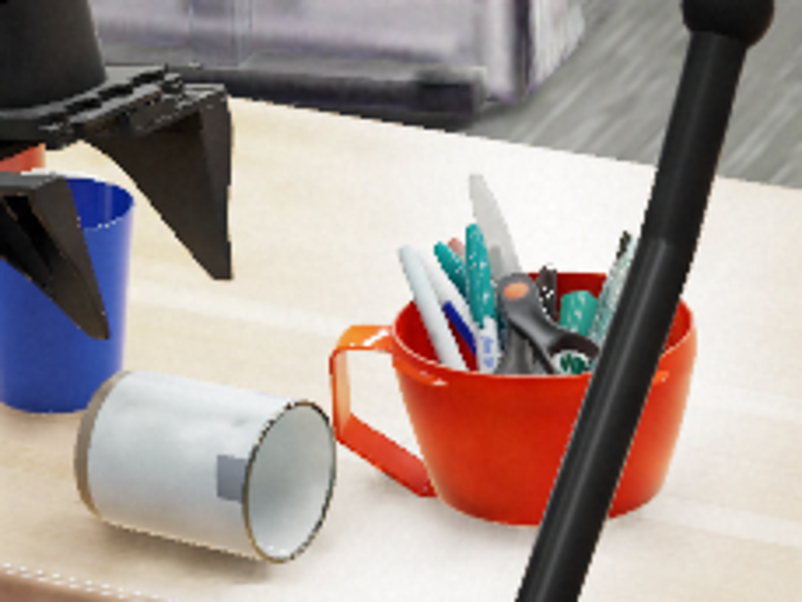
Prompt: Could you tell me the width of the cylinder near [162, 460]? Use m.
Response: about 0.07 meters

Prompt: What's your best estimate of how long the cylinder near [162, 460] is? Use m.
Response: about 0.12 meters

Prompt: Give me the range from the camera to the scissors. Use m.
Response: about 2.77 meters

